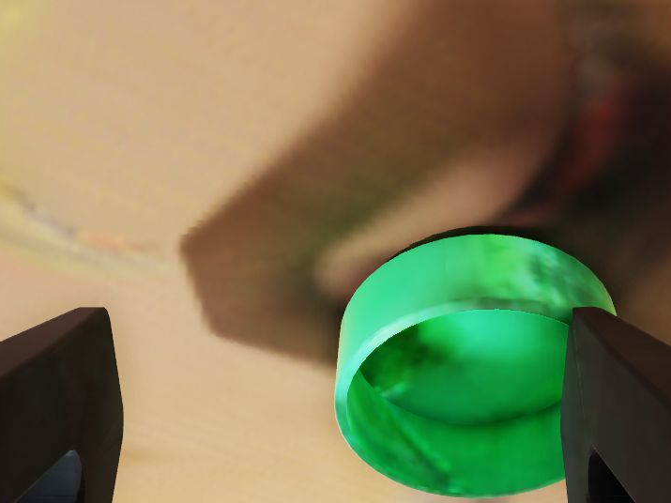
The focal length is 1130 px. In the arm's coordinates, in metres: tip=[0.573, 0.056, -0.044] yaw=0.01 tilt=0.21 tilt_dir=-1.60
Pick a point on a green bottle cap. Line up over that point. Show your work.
Green bottle cap: pixel (438, 403)
Spot straight below the gripper: (345, 285)
Gap right in the picture ≈ 0.010 m
Gap up in the picture ≈ -0.016 m
Picture right, in the arm's axes = (cos(yaw), sin(yaw)) = (cos(0.01), sin(0.01)) = (1.000, 0.010)
Picture up, in the arm's axes = (-sin(yaw), cos(yaw)) = (-0.010, 1.000)
Move = gap right · picture right + gap up · picture up = 0.010 · (1.000, 0.010) + (-0.016) · (-0.010, 1.000) = (0.010, -0.016) m
Target = tip + move = (0.573, 0.056) + (0.010, -0.016) = (0.583, 0.040) m
Distance to move = √(0.010² + (-0.016)²) = 0.019 m
Already lined up (within 0.02 m)? 0.019 < 0.02, so yes
